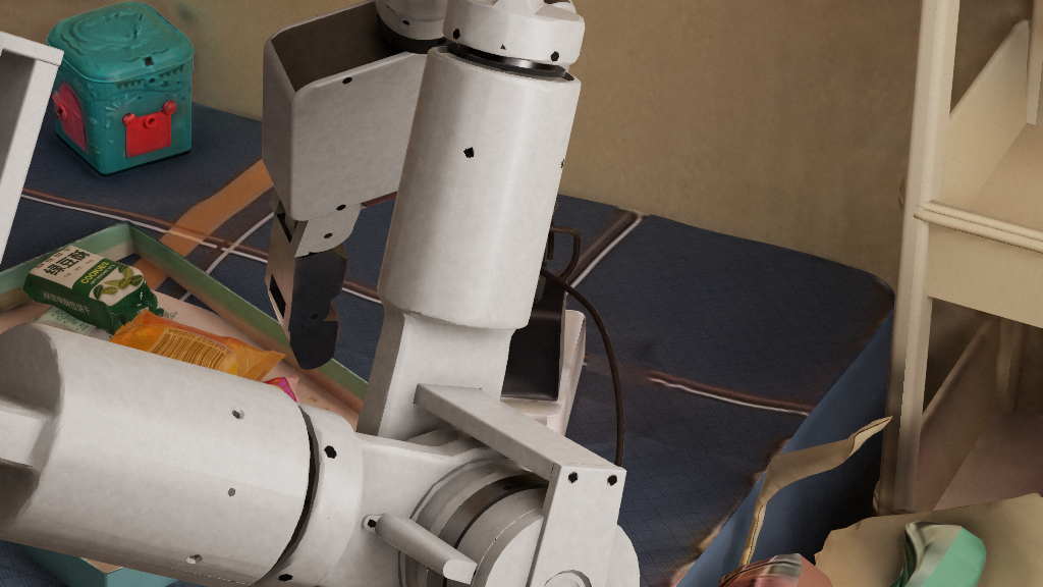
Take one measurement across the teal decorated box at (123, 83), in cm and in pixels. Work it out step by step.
Actual size ≈ 11.1 cm
Endpoints: (115, 3), (133, 169)
Size in pixels = √((133 - 115)² + (169 - 3)²) = 167 px
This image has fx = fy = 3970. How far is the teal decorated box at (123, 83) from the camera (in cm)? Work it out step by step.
Depth = focal length · actual size / size in pixels = 3970 · 11.1 / 167 = 263.9 cm
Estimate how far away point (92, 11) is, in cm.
261.5
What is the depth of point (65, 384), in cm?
166.0
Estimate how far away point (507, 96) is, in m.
1.809
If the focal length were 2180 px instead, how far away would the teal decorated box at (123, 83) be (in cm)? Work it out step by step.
Depth = focal length · actual size / size in pixels = 2180 · 11.1 / 167 = 144.9 cm
